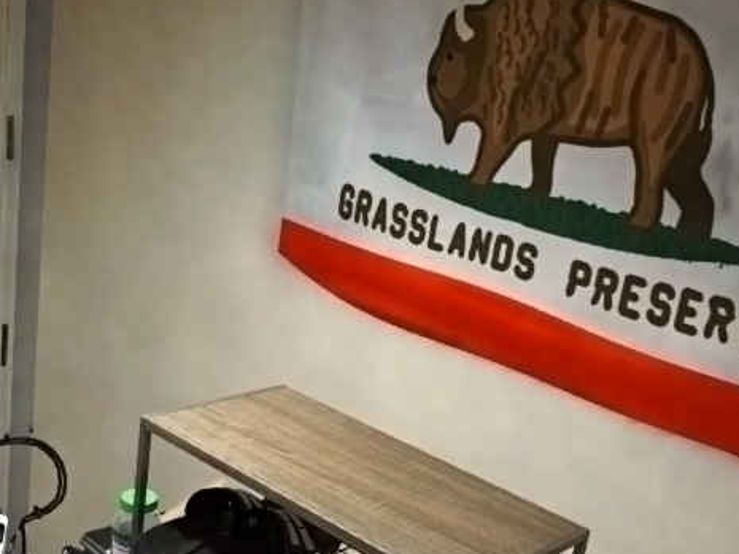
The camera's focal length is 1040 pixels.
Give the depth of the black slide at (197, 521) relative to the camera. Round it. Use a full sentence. The black slide at (197, 521) sits 1.7 metres from the camera.
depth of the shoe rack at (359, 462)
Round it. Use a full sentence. From the lens, the shoe rack at (359, 462) is about 1.5 metres away.
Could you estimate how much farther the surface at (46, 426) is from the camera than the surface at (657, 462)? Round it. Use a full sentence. Behind the surface at (657, 462), at a greater camera distance, sits the surface at (46, 426), by 1.5 metres.
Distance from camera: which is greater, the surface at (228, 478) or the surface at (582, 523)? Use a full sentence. For the surface at (228, 478) versus the surface at (582, 523), the deeper object is the surface at (228, 478).
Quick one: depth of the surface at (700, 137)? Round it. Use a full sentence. The depth of the surface at (700, 137) is 1.7 metres.
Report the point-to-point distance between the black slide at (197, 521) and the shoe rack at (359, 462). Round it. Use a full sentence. From the black slide at (197, 521) to the shoe rack at (359, 462) it is 0.3 metres.
